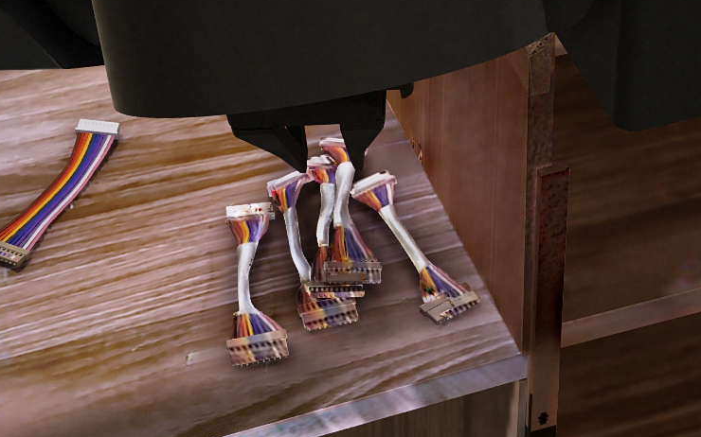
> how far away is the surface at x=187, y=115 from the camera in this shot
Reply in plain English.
The depth is 70 cm.
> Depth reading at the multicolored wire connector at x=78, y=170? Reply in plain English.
It's roughly 140 cm from the lens.
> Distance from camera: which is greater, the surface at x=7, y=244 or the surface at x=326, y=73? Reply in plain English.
Probably the surface at x=7, y=244.
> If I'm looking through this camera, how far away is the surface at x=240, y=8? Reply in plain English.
Maybe 69 cm.
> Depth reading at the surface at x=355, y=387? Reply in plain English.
The surface at x=355, y=387 sits about 130 cm away.
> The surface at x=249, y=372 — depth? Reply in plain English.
130 cm, roughly.
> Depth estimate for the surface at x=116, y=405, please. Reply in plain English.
Its depth is about 129 cm.
